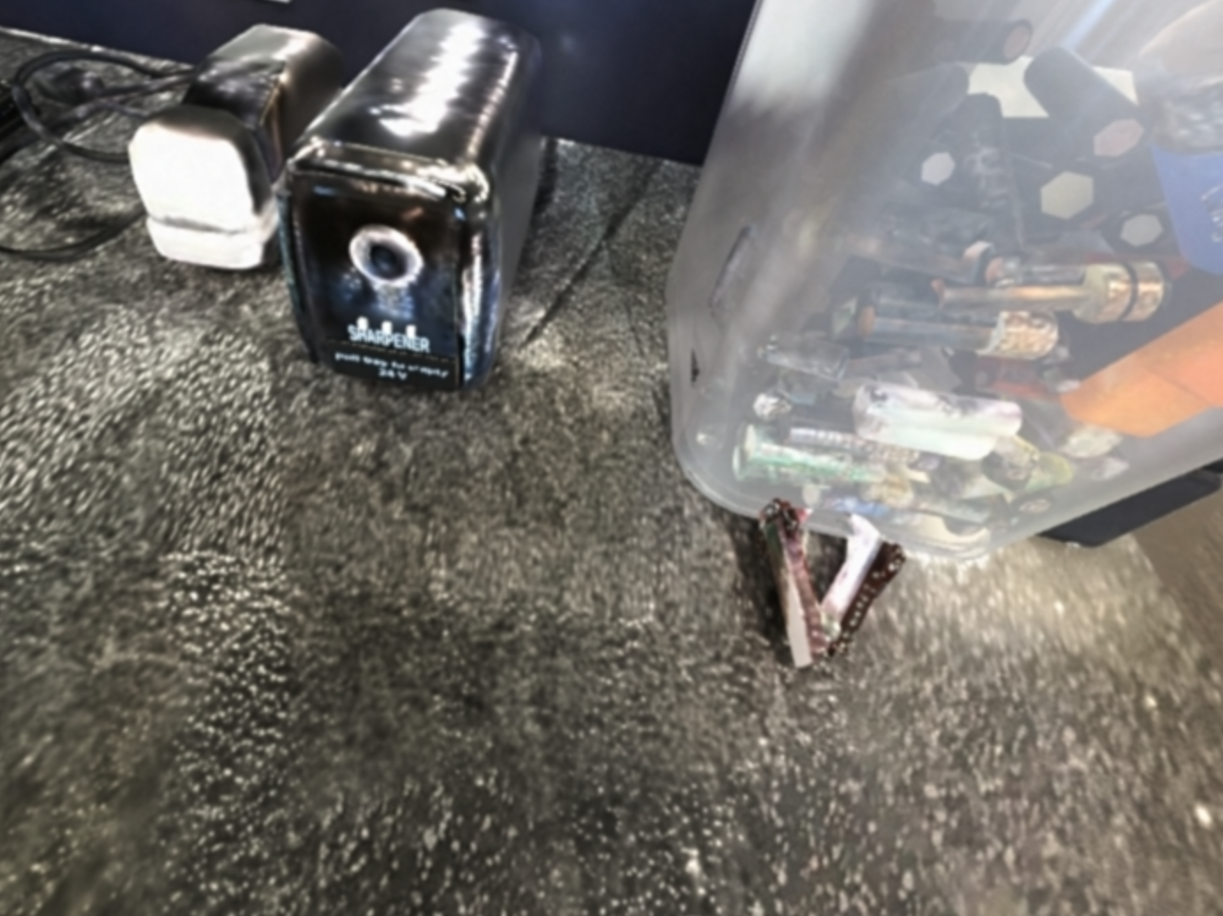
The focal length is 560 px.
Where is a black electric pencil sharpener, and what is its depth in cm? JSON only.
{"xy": [369, 286], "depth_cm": 19.9}
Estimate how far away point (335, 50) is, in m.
0.324
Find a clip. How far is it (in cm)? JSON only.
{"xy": [779, 532], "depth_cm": 19.8}
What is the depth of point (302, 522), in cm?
20.1
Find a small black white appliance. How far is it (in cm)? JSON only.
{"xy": [233, 169], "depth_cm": 23.4}
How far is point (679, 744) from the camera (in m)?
0.175
